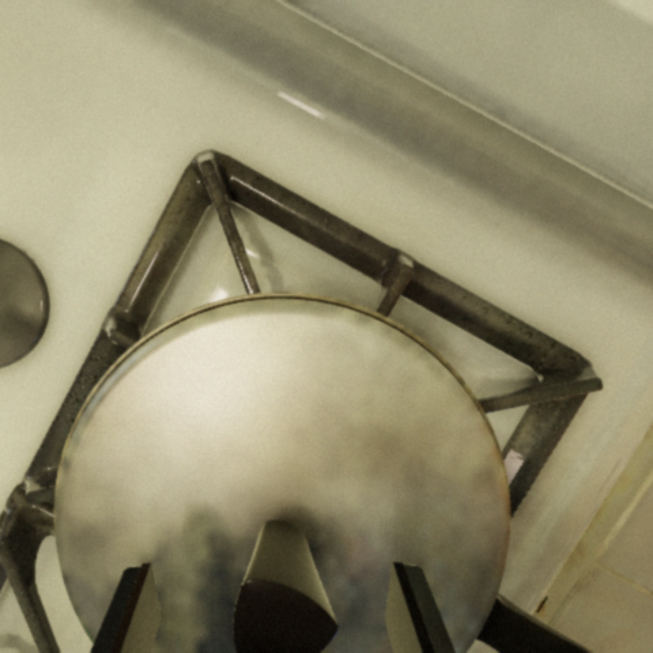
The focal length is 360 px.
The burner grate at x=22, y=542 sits eighteen centimetres from the gripper's fingertips.
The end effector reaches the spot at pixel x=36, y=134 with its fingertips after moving fourteen centimetres to the left, thirteen centimetres up and sixteen centimetres forward.
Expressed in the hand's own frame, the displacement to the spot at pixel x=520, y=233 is fourteen centimetres to the right, eight centimetres up and fourteen centimetres forward.
